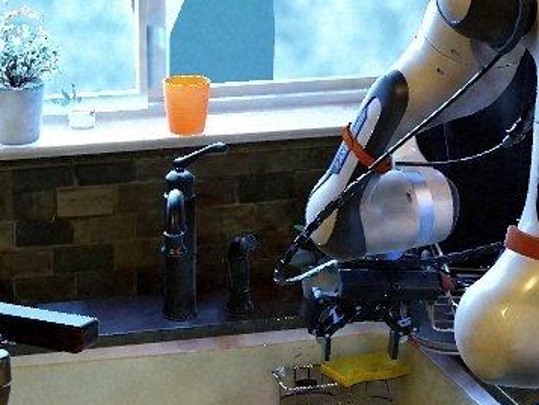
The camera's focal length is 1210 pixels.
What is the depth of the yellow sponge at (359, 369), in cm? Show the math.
Physical span ≈ 12.2 cm
Opposite edges: (325, 376), (402, 361)
Span in the image = √((402 − 325)² + (376 − 361)²) = 78 px
Distance from the camera = focal length × physical span ÷ span in the image = 1210 × 12.2 ÷ 78 = 189.3 cm
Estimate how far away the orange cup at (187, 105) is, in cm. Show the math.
Physical span ≈ 6.8 cm
Opposite edges: (164, 105), (208, 105)
Span in the image = 208 − 164 = 44 px
Distance from the camera = focal length × physical span ÷ span in the image = 1210 × 6.8 ÷ 44 = 187.0 cm
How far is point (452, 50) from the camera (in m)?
1.267
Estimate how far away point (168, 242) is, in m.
1.631
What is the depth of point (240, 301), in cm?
191.4
